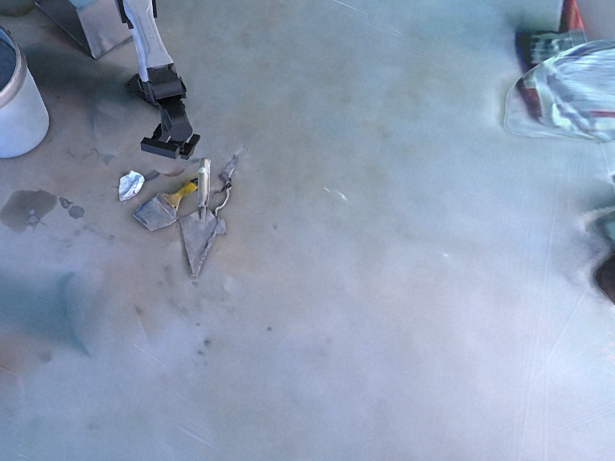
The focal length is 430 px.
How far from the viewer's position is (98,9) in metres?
1.322

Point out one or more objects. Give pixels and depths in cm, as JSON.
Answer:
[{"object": "paint brush", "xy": [153, 210], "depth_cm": 135.1}, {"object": "trowel", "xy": [194, 223], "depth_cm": 136.9}, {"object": "small whitish chunk", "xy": [131, 189], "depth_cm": 135.6}]

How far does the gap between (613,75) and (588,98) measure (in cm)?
24.4

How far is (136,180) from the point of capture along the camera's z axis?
135.7cm

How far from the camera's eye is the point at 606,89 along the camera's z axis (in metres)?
1.777

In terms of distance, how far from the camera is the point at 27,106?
118.8cm

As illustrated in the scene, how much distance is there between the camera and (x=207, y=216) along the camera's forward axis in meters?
1.390

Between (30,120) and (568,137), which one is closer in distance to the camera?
(30,120)

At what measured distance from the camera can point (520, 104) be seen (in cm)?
175.6

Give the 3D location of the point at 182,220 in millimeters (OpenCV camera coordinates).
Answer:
(-395, -32, 1370)

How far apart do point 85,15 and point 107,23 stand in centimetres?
10.0

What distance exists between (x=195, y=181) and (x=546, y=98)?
4.700 feet

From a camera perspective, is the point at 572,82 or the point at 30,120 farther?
the point at 572,82

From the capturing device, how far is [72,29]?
1.468 metres

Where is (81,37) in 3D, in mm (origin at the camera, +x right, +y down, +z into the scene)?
(-763, -652, 1466)

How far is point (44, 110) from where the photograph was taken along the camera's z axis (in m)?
1.318

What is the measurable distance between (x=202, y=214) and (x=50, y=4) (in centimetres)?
90.1

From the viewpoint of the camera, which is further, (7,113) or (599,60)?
(599,60)
